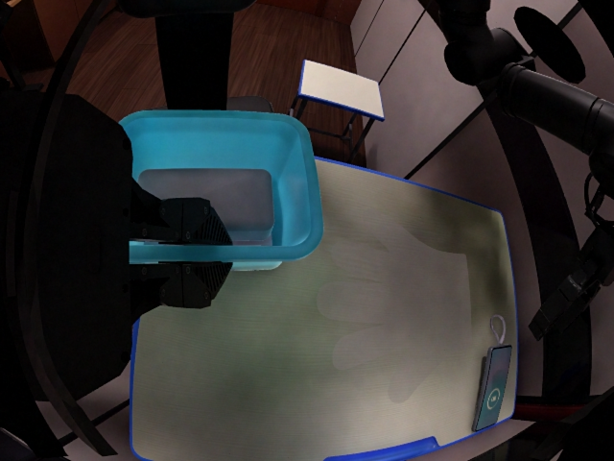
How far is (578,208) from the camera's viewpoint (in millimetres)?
306

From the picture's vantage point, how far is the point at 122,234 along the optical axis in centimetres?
6.9

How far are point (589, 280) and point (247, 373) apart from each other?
44.1 cm

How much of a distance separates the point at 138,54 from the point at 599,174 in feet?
7.116

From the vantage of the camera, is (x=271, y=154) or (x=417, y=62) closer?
(x=271, y=154)

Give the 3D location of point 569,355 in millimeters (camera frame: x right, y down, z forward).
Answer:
(478, 228, 269)

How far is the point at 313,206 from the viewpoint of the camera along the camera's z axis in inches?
8.36

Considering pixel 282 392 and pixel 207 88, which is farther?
pixel 207 88

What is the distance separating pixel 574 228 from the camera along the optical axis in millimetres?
314

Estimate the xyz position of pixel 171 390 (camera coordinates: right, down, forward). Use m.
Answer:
(-0.154, 0.181, 0.234)

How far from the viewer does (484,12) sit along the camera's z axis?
0.694ft

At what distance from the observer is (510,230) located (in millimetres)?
479

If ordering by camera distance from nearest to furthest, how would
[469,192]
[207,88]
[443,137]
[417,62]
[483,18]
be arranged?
[483,18] < [207,88] < [469,192] < [443,137] < [417,62]

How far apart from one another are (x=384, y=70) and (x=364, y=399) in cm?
150.4

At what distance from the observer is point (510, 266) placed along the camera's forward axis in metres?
0.448

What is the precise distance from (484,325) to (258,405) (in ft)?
1.287

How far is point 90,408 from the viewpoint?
26.4 centimetres
